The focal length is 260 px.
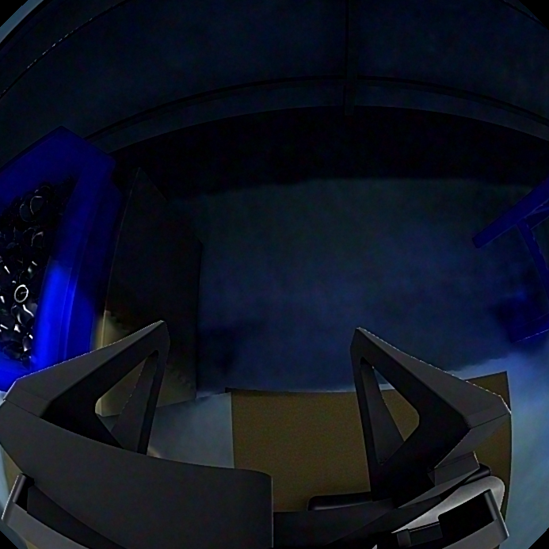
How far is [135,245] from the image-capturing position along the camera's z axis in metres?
0.421

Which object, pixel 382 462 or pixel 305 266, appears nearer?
pixel 382 462

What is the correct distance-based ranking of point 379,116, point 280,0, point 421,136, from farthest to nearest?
point 379,116
point 421,136
point 280,0

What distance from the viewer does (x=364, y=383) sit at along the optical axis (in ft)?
0.325

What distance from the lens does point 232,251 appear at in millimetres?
737

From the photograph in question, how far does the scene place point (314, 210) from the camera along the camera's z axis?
0.750m

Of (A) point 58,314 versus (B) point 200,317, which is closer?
(A) point 58,314

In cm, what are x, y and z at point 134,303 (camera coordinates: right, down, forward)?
(-24.9, 5.1, 40.5)

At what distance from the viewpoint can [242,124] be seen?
37.21 inches

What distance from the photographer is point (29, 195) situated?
359 millimetres

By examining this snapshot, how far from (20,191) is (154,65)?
707mm

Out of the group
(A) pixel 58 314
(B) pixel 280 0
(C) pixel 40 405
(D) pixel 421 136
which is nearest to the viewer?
(C) pixel 40 405

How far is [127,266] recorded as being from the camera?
0.395 meters

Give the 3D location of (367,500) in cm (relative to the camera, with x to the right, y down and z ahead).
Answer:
(21.0, 50.1, 38.5)

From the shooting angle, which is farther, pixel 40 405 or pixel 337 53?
pixel 337 53

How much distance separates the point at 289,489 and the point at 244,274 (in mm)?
601

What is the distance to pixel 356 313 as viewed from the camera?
2.069ft

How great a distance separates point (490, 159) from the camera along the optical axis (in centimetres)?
75.2

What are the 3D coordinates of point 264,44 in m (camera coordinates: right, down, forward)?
(-0.033, -0.826, 0.658)

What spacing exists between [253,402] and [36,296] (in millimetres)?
524

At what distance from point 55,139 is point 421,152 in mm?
1079

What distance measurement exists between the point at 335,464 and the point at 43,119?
1780 millimetres

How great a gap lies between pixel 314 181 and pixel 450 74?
835mm
